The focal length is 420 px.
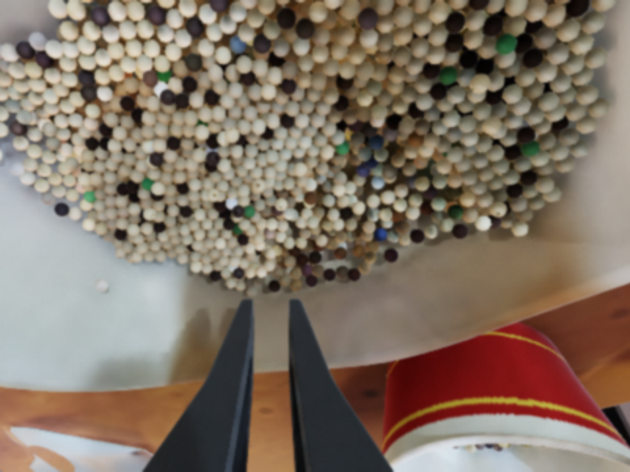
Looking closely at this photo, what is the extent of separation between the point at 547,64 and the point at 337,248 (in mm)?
101

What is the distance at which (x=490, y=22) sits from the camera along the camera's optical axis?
0.121 m

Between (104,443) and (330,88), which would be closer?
(330,88)

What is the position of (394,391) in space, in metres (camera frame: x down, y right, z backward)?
(0.084, 0.042, -0.231)

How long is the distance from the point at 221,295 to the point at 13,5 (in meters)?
0.143

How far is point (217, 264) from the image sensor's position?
0.194m

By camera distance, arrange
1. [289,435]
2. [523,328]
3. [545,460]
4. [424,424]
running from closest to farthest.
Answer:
[424,424], [523,328], [545,460], [289,435]

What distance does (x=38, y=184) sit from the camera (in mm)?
162

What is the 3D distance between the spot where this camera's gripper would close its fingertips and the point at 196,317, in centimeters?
9.5

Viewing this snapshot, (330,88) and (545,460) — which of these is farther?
(545,460)

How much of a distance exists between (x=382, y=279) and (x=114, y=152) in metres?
0.125

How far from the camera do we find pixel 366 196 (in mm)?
184

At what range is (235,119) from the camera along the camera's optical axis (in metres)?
0.154

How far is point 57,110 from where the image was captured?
14.9 centimetres

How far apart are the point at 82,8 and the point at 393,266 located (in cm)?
15.1

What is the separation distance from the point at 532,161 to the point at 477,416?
108mm

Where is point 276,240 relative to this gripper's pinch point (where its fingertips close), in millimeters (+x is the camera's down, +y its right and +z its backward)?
(-20, -5, -74)

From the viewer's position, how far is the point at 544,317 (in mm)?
234

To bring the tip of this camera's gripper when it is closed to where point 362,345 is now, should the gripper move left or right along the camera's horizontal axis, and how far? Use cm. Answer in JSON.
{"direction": "right", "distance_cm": 3.4}

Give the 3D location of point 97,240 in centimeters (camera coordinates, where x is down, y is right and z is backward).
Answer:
(0.2, -10.2, -18.7)

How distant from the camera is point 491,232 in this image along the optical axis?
0.566 ft

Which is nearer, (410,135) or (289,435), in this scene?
(410,135)

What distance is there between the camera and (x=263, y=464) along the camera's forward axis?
14.71 inches

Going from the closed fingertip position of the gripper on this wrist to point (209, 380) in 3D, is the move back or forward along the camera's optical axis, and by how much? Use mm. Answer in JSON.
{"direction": "back", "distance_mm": 37}

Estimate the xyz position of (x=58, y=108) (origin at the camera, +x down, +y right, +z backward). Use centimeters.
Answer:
(-4.8, -9.7, -15.0)

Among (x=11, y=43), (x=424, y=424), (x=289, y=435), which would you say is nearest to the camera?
(x=11, y=43)
